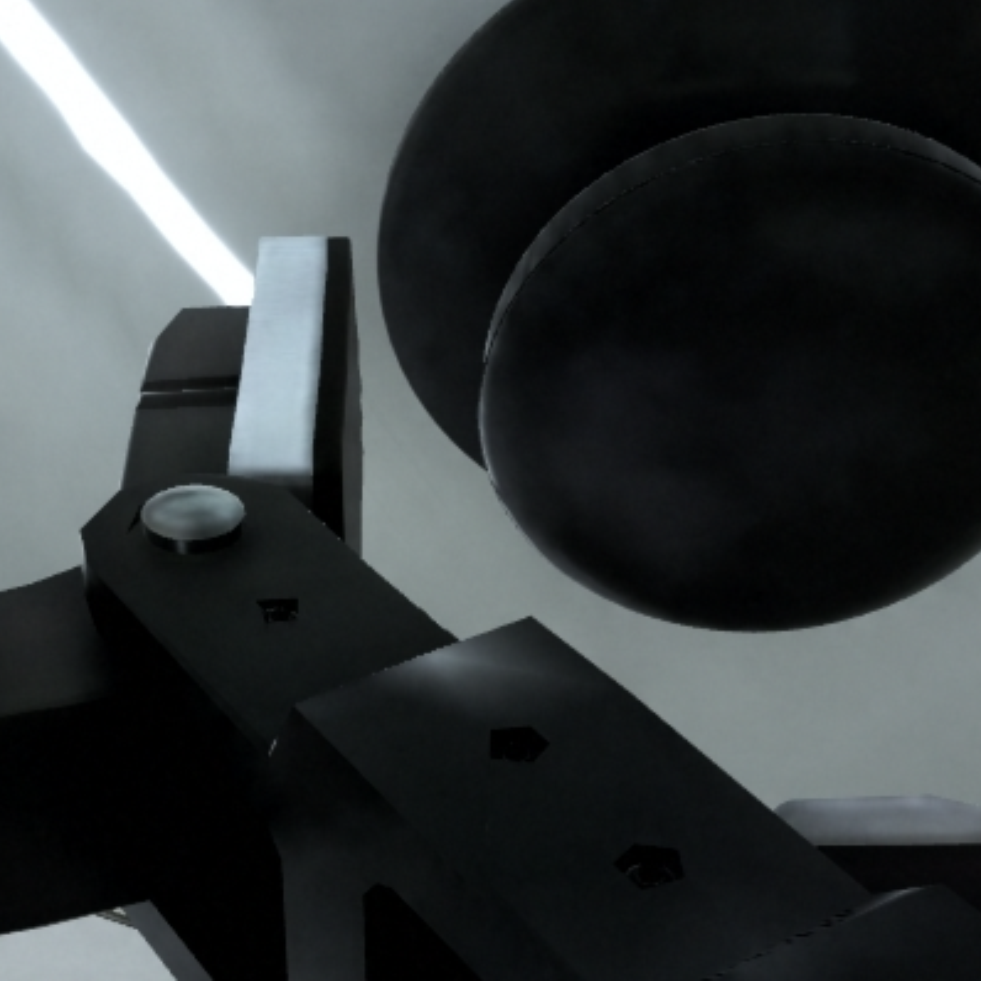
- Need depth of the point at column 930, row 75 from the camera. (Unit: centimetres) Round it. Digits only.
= 17
